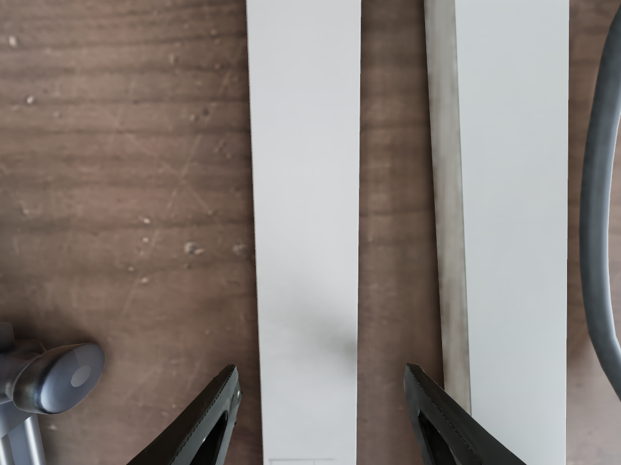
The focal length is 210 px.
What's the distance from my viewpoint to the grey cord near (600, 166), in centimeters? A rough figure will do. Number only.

9

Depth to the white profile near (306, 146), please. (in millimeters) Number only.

79

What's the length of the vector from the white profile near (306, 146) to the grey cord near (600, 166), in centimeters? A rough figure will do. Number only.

13

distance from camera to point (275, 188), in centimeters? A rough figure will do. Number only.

8

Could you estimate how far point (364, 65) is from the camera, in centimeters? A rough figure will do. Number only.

9

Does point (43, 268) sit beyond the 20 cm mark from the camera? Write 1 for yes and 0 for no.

0

